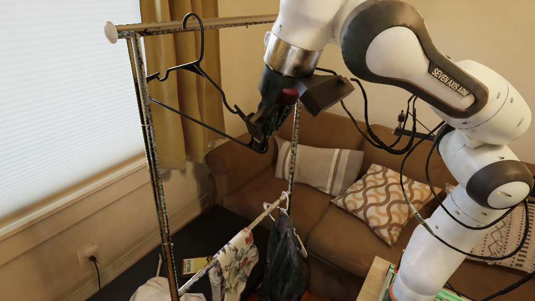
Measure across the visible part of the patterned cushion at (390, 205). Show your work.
Real size ≈ 39.0 cm
Edge pixels: (357, 181), (409, 220)
Apparent size = sqrt((409 - 357)^2 + (220 - 181)^2) = 65 px
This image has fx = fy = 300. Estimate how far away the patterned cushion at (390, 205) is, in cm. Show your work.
Distance from the camera = focal length * real size / apparent size = 300 * 39.0 / 65 = 180.0 cm
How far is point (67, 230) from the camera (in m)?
1.581
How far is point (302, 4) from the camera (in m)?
0.411
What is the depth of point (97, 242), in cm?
176.7
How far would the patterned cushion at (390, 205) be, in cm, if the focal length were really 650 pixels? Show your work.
Distance from the camera = focal length * real size / apparent size = 650 * 39.0 / 65 = 390.0 cm
